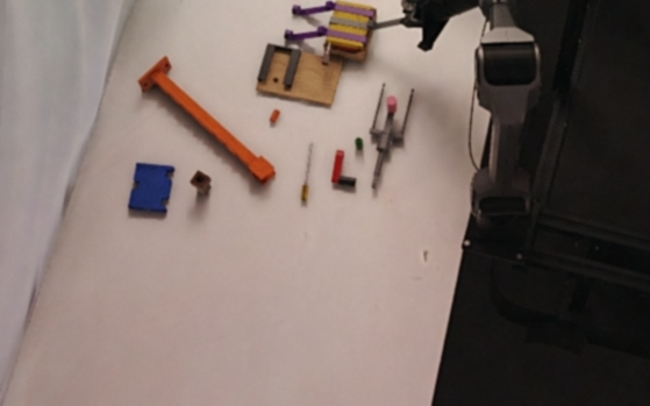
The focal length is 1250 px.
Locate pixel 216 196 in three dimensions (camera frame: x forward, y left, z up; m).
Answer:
(2.255, 0.192, 0.012)

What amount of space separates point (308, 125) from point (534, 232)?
1.488 feet

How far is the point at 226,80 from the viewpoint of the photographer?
233.3 cm

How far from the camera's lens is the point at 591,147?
2242 mm

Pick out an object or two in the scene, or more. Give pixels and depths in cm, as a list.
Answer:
- fork (393, 102): 222.5 cm
- blue block (147, 194): 225.1 cm
- post (264, 170): 222.7 cm

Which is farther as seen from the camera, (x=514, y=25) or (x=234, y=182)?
(x=234, y=182)

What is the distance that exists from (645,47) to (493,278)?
66.3 centimetres

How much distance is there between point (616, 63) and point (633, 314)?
1.972ft

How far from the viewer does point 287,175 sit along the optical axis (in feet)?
7.409

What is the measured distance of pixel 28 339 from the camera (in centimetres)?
219.0

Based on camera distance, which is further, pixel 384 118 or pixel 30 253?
pixel 384 118

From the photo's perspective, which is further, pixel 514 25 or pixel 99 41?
pixel 99 41

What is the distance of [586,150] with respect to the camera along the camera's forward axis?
224.0 centimetres

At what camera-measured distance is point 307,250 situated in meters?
2.205

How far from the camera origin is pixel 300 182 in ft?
7.387

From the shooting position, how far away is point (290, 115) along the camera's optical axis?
2.299 metres

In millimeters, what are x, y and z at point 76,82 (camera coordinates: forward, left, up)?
(2079, 403, 197)

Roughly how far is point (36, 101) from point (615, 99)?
1.024 metres
